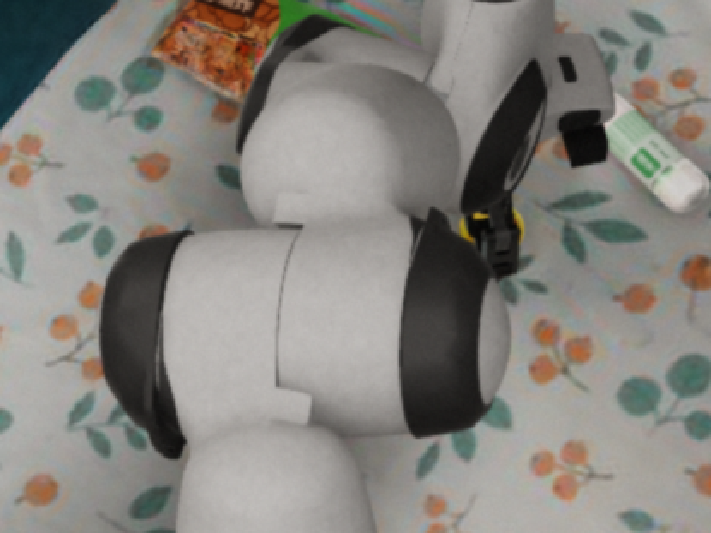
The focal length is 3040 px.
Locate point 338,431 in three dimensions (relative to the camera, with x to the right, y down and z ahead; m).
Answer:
(-0.009, 0.086, 1.583)

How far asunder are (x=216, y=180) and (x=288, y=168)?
26.89 inches

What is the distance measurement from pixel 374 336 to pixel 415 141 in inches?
5.75

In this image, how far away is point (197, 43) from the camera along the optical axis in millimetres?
2328

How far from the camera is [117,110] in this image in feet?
7.650

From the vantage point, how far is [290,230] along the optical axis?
1.601m

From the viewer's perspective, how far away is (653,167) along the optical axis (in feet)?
7.379

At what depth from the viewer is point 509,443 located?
217.5 centimetres

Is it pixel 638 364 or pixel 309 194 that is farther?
pixel 638 364

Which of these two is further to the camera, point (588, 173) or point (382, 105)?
point (588, 173)

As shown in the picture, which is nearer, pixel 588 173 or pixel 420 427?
pixel 420 427

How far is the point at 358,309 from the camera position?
5.089 feet

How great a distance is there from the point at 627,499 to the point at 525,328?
0.155 meters

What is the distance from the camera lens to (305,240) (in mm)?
1583

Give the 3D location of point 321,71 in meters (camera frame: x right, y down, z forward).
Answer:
(-0.019, -0.109, 1.690)

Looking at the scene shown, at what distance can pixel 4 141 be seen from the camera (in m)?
2.324

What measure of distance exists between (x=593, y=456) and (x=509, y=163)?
31.2 centimetres
